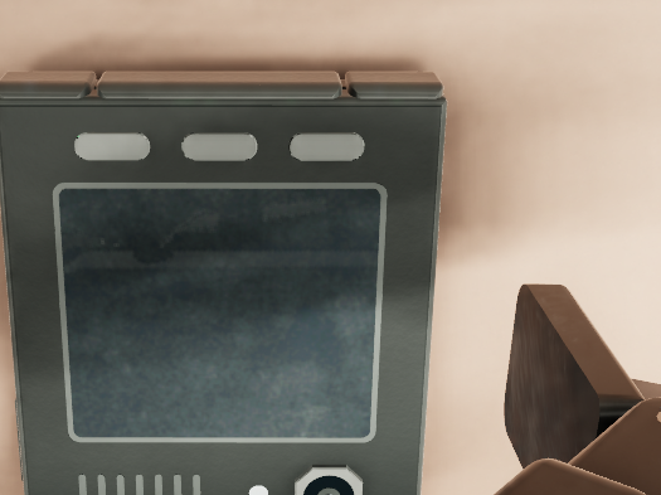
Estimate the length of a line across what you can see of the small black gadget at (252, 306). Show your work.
Physical size ≈ 7.1 cm
Edges: (8, 306), (433, 306)
Size in the image = 433 − 8 = 425 px
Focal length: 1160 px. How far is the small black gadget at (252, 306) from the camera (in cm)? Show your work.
Depth = focal length × physical size / size in the image = 1160 × 7.1 / 425 = 19.4 cm
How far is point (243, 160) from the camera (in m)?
0.18
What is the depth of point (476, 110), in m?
0.20
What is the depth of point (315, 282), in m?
0.19
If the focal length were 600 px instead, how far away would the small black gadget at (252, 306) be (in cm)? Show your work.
Depth = focal length × physical size / size in the image = 600 × 7.1 / 425 = 10.0 cm
